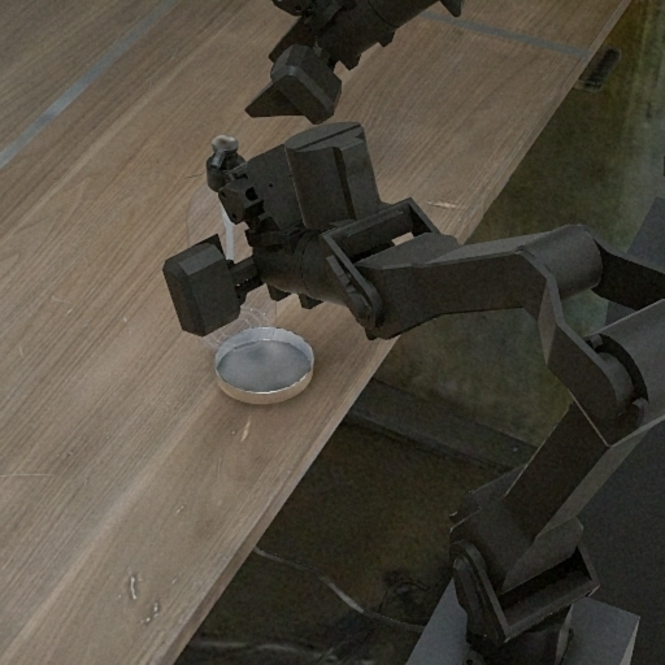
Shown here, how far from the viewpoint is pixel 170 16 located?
1781mm

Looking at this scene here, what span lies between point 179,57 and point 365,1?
1.445ft

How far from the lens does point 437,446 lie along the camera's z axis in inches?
96.28

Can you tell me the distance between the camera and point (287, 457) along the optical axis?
1.27m

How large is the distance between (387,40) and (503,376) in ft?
3.70

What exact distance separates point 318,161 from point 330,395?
315mm

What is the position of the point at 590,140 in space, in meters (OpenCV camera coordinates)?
(0.343, -0.255, 2.065)

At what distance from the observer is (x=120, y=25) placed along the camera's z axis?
1767 millimetres

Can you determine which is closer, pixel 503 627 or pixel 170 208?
pixel 503 627

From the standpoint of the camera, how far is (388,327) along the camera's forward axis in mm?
1038

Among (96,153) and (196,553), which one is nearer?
(196,553)

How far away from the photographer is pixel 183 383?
4.381 feet

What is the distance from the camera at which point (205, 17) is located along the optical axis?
1779 millimetres

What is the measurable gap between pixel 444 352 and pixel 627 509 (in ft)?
2.75

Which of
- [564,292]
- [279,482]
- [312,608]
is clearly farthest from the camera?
[312,608]

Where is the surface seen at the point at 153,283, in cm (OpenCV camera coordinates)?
(-16.5, -4.5, 143.3)

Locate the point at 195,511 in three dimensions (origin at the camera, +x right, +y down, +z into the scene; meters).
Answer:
(-0.109, 0.142, 1.229)

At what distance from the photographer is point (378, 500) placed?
2.39m

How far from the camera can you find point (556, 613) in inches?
42.49

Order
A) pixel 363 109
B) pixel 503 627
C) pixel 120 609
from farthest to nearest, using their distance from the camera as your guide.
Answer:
pixel 363 109 > pixel 120 609 > pixel 503 627

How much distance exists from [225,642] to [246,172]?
120.2 centimetres

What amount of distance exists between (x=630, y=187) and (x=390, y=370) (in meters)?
0.59
